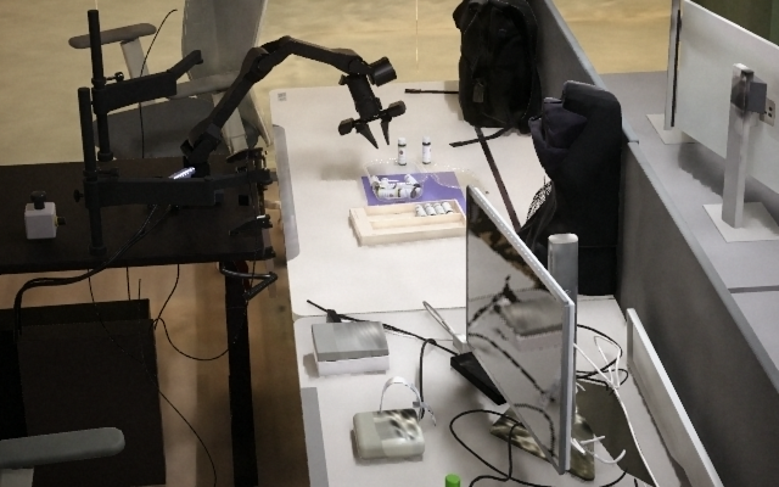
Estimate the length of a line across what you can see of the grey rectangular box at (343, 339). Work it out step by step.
True size: about 16.2 cm
Edges: (313, 343), (385, 335)
Size in pixels = sqrt((385 - 313)^2 + (343 - 335)^2) = 72 px
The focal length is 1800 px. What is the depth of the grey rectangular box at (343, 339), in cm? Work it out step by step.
Depth = focal length * true size / size in pixels = 1800 * 16.2 / 72 = 405.0 cm
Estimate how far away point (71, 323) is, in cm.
478.3
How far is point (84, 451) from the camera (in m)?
3.708
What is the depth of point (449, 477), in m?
3.322
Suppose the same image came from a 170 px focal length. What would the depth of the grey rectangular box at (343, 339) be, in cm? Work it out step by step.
Depth = focal length * true size / size in pixels = 170 * 16.2 / 72 = 38.2 cm
